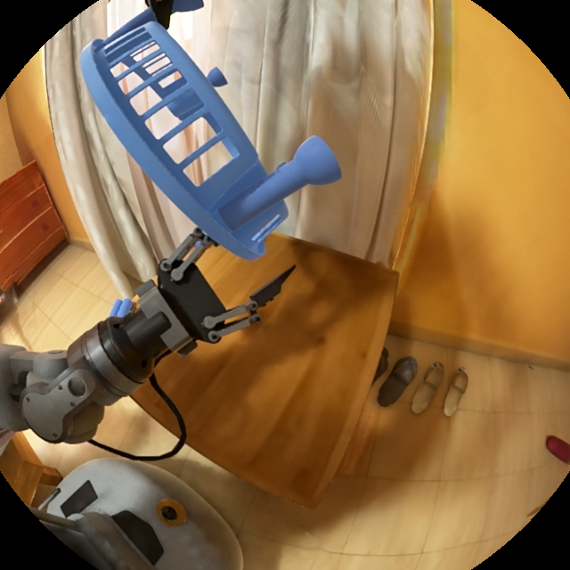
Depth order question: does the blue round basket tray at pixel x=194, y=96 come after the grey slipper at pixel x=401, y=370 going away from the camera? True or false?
false
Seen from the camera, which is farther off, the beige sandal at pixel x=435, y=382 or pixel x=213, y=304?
the beige sandal at pixel x=435, y=382
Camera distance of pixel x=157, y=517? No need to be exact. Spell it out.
twenty-eight centimetres
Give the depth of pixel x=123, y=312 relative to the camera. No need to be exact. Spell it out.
thirty-seven centimetres
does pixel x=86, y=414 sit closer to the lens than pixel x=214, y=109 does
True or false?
false
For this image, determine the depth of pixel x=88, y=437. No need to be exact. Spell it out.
fourteen centimetres
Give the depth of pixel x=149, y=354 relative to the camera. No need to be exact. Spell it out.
eighteen centimetres
